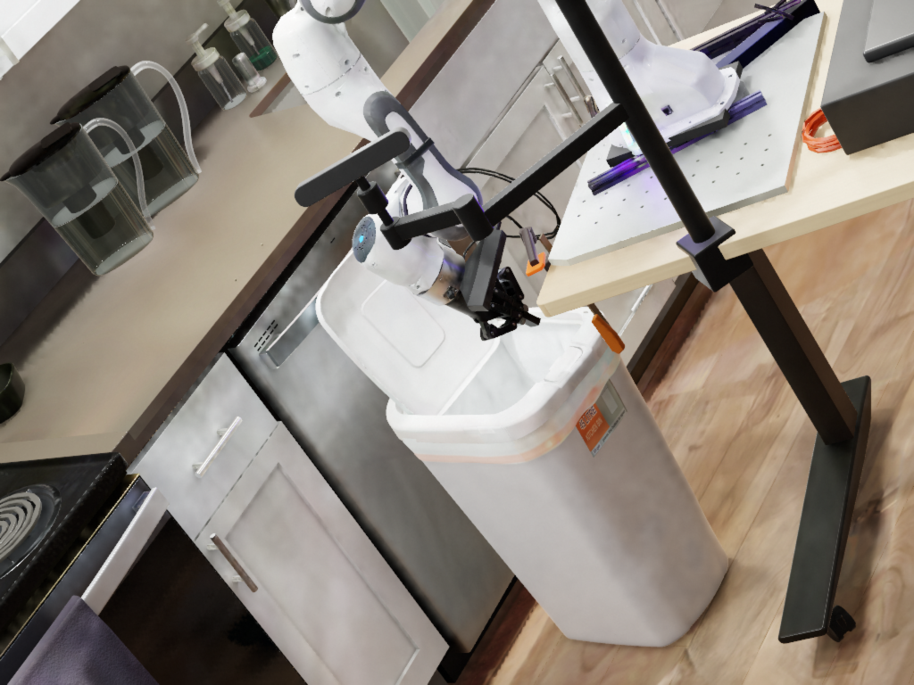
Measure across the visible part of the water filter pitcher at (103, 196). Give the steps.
Physical size ≈ 27.5 cm
Edges: (44, 137), (149, 242)
Apparent size = √((149 - 44)² + (242 - 137)²) = 148 px
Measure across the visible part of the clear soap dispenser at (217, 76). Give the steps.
Physical size ≈ 17.1 cm
Edges: (193, 33), (235, 106)
Apparent size = √((235 - 193)² + (106 - 33)²) = 84 px
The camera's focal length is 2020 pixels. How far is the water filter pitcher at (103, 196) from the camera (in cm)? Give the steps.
Distance = focal length × physical size / apparent size = 2020 × 27.5 / 148 = 375.3 cm
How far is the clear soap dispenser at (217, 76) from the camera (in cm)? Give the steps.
Distance = focal length × physical size / apparent size = 2020 × 17.1 / 84 = 411.2 cm
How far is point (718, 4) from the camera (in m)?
4.552
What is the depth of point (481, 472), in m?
3.435
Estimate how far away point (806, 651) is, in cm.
337.8
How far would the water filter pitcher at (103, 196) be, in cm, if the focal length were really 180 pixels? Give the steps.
Distance = focal length × physical size / apparent size = 180 × 27.5 / 148 = 33.4 cm
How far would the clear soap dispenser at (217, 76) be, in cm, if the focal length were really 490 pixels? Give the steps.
Distance = focal length × physical size / apparent size = 490 × 17.1 / 84 = 99.8 cm
